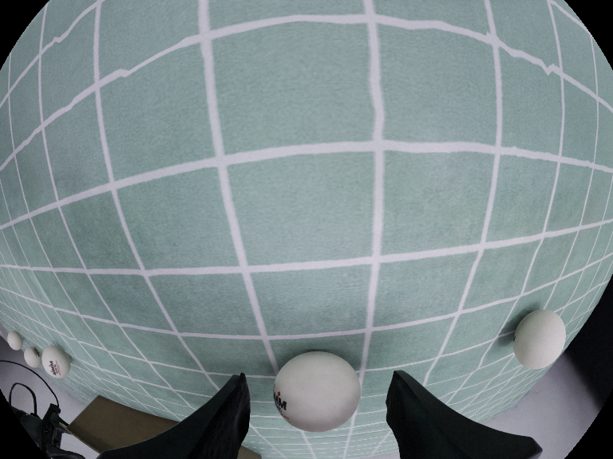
which nearer the white table tennis ball located at (309, 396) or point (422, 328): the white table tennis ball located at (309, 396)
point (100, 200) distance to camera: 71 millimetres
camera-to-point (342, 139) distance: 65 millimetres
viewer distance to point (451, 177): 69 millimetres
measured depth of point (259, 263): 83 millimetres
point (257, 231) range from camera: 78 millimetres
